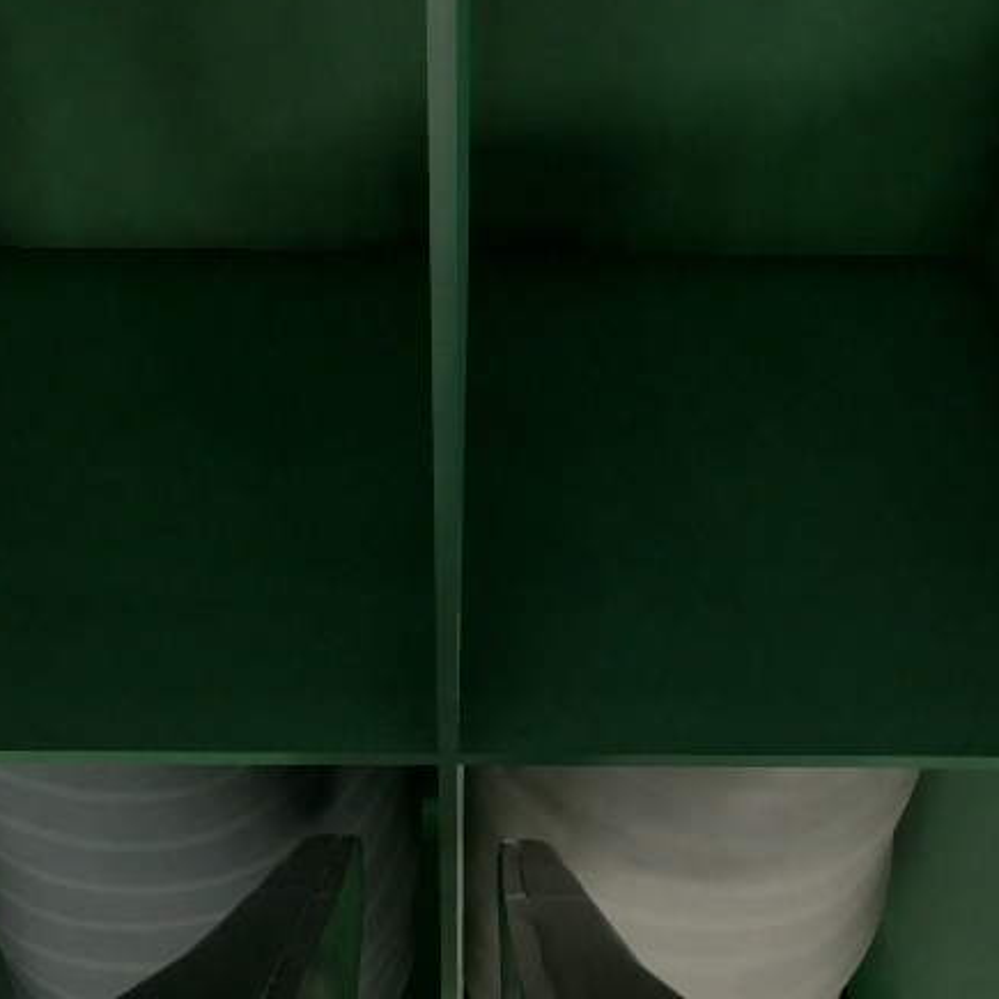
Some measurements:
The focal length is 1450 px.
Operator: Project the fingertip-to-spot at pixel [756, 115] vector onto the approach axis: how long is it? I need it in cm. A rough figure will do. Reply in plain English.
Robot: Only counting the approach direction, the spot at pixel [756, 115] is forward of the fingertip plane by 6 centimetres.
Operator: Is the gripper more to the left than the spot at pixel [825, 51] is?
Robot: Yes.
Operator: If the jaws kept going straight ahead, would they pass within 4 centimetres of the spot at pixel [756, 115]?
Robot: No.
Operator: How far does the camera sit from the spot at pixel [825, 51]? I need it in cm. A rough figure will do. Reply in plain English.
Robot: The photo places the spot at pixel [825, 51] at a depth of 15 centimetres.
